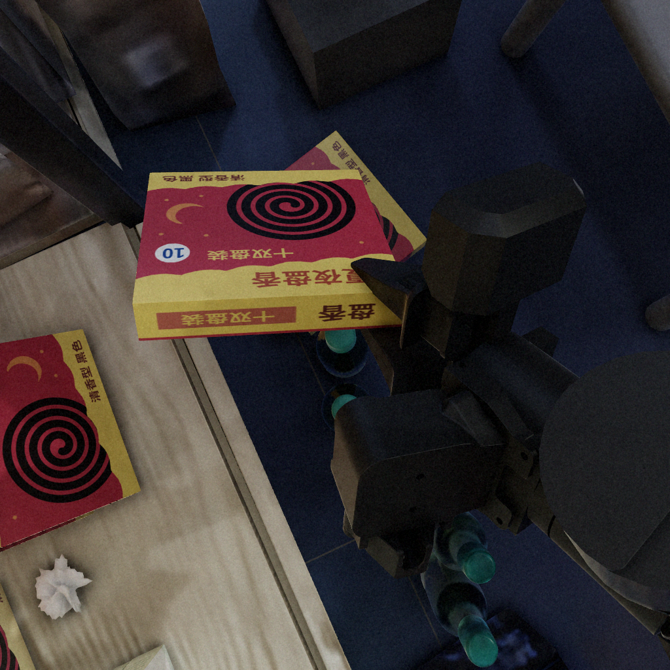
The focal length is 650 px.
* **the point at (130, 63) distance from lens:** 541 millimetres
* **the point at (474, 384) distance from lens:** 246 millimetres
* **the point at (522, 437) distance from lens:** 233 millimetres
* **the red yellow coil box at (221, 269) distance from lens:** 321 millimetres
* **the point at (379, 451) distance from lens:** 225 millimetres
